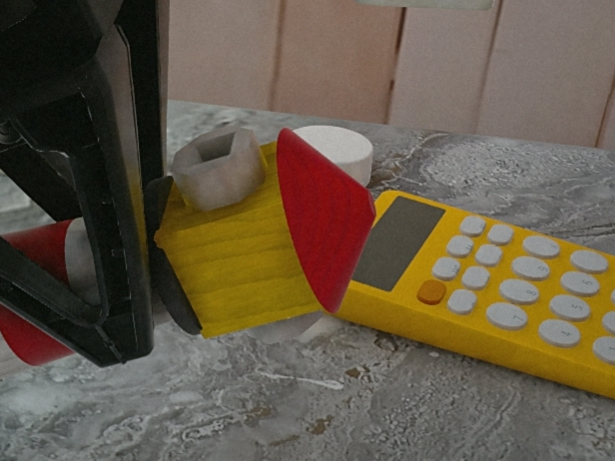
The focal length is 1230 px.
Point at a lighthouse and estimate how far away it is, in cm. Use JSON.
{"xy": [278, 221], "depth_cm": 25.0}
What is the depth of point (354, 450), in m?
0.385
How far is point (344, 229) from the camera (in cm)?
25.5
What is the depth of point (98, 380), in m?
0.406
